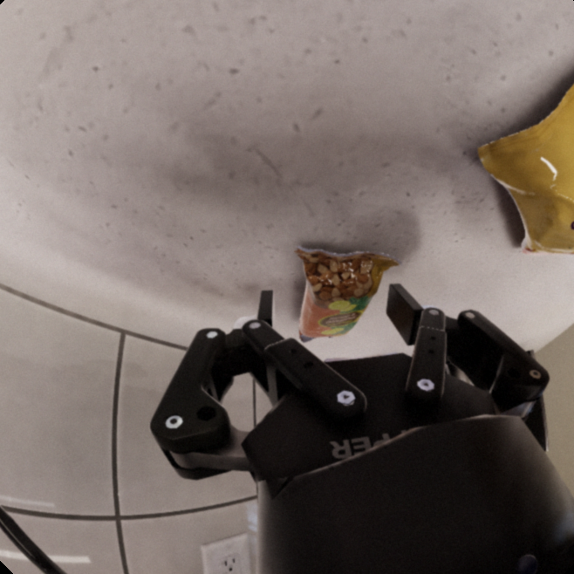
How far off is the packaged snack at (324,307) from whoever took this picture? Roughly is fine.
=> 15 cm or so.
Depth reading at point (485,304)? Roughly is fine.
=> Approximately 24 cm.
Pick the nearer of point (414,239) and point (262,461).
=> Point (262,461) is nearer.
